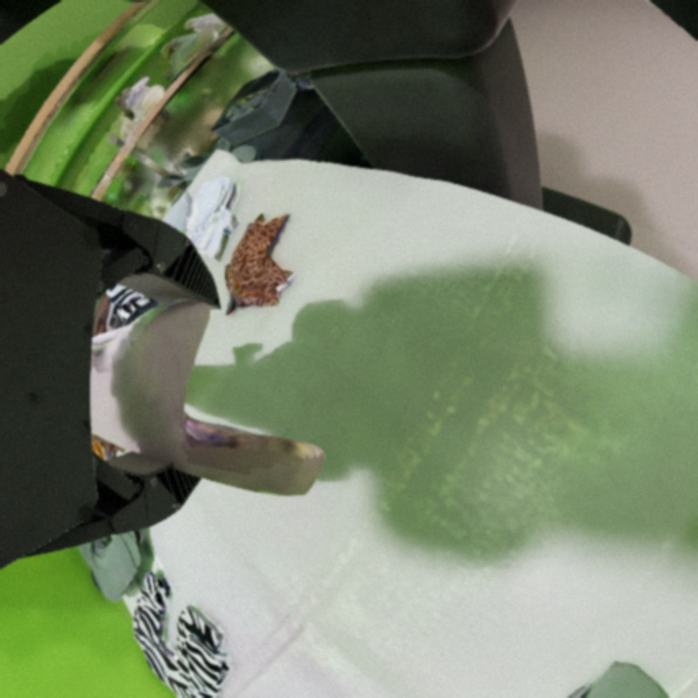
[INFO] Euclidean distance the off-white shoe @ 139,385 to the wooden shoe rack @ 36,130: 62.7 centimetres
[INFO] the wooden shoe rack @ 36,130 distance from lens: 31.6 centimetres
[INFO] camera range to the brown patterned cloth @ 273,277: 30.0 centimetres
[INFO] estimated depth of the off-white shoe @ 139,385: 12.1 centimetres
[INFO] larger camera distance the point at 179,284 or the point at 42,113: the point at 42,113
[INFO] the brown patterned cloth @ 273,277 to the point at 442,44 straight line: 23.4 centimetres
